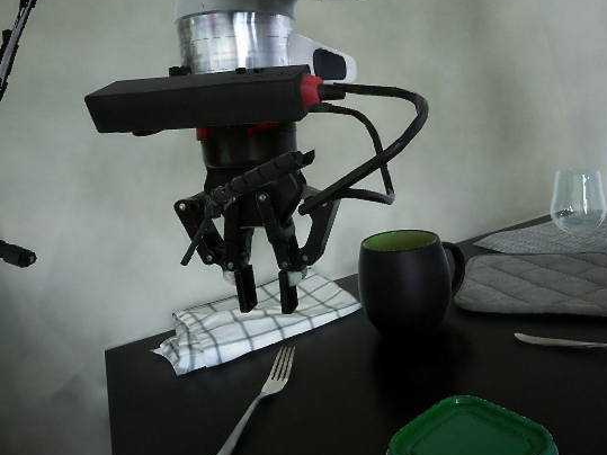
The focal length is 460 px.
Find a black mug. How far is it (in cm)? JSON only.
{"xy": [408, 291], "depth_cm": 47.3}
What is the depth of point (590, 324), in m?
0.498
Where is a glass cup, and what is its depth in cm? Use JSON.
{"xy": [579, 207], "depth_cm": 77.4}
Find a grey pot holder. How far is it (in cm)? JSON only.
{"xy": [562, 285], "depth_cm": 58.4}
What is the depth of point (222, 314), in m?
0.564
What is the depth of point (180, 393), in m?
0.463
